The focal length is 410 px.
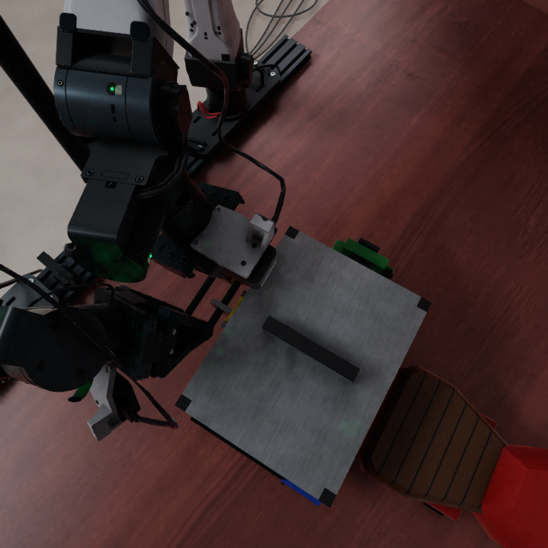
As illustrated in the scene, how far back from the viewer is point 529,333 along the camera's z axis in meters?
0.594

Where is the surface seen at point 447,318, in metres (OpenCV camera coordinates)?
(0.251, 0.065, 0.602)

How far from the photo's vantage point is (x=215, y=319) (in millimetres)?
468

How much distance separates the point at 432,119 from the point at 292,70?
0.257 m

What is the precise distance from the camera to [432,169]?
68.0cm

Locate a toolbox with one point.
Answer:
(335, 334)

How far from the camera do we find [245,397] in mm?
400

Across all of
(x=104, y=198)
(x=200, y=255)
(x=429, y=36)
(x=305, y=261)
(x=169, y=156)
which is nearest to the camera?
(x=104, y=198)

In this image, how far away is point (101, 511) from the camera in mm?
526

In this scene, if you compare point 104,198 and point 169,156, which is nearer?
point 104,198

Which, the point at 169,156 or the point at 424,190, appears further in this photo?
the point at 424,190

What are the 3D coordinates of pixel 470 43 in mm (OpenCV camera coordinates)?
(362, -424, 763)

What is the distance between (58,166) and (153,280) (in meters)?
1.199

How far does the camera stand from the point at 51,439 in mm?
554

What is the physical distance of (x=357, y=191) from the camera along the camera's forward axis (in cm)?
66.8

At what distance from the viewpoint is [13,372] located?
0.287 meters

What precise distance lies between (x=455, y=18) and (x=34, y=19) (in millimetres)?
1811

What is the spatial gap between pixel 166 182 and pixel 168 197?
48 millimetres
